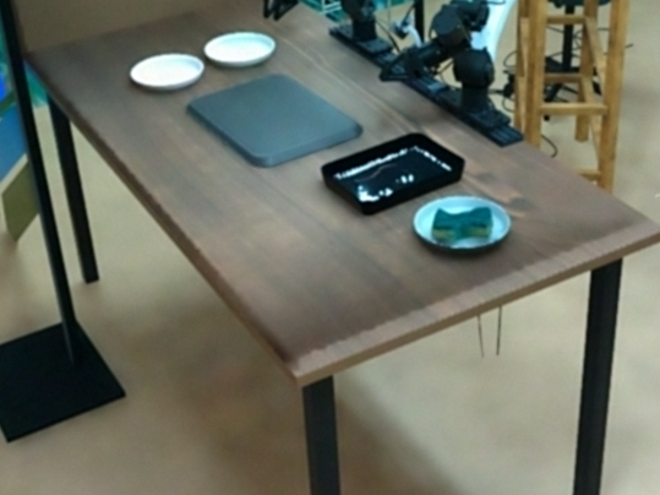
how far between the large dark grey tray at pixel column 274, row 117 and the small black tray at pixel column 413, row 158
a. 0.60 m b. 1.46 m c. 0.93 m d. 0.38 m
d
Depth reading at the large dark grey tray at pixel column 274, row 117?
a. 1.36 m b. 2.68 m c. 5.30 m
b
Roughly how much farther back than the small black tray at pixel column 413, row 158 is the surface at column 435, row 402?
a. 0.34 m b. 0.50 m
b
Does the camera see the surface at column 409, row 264 from a shorter distance than the surface at column 107, row 81?
a. No b. Yes
b
Which object lies further away from the lens, the surface at column 334, row 471 or the surface at column 183, row 370?
a. the surface at column 183, row 370 b. the surface at column 334, row 471
a
Which of the surface at column 359, row 146 and the white plate at pixel column 222, row 49 is at the greater distance from the camera?
a. the surface at column 359, row 146 b. the white plate at pixel column 222, row 49
b
Looking at this photo, what's the depth of the surface at column 184, row 82?
a. 6.17 m b. 0.62 m c. 2.86 m d. 1.33 m
c
